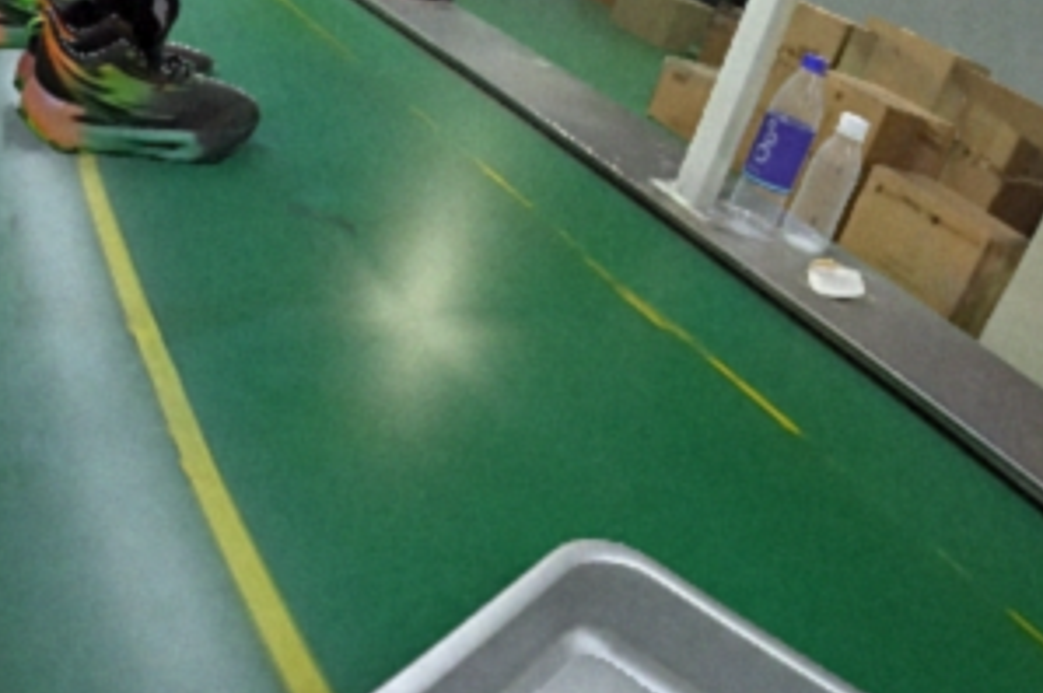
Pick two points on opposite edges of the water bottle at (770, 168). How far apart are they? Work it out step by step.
Real size ≈ 23.0 cm
Endpoints: (743, 233), (819, 56)
Size in pixels = √((819 - 743)² + (233 - 56)²) = 193 px
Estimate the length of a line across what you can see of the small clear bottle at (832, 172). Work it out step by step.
Real size ≈ 18.0 cm
Endpoints: (798, 248), (859, 115)
Size in pixels = √((859 - 798)² + (248 - 115)²) = 146 px
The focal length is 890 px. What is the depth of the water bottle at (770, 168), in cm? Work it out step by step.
Depth = focal length · real size / size in pixels = 890 · 23.0 / 193 = 106.1 cm
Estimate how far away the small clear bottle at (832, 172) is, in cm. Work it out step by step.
Depth = focal length · real size / size in pixels = 890 · 18.0 / 146 = 109.7 cm
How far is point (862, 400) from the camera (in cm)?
80.7
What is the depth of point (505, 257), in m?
0.820
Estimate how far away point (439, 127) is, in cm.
110.1
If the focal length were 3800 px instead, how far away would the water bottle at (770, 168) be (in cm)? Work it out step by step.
Depth = focal length · real size / size in pixels = 3800 · 23.0 / 193 = 452.8 cm
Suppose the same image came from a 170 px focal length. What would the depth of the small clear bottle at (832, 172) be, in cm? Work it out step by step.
Depth = focal length · real size / size in pixels = 170 · 18.0 / 146 = 21.0 cm
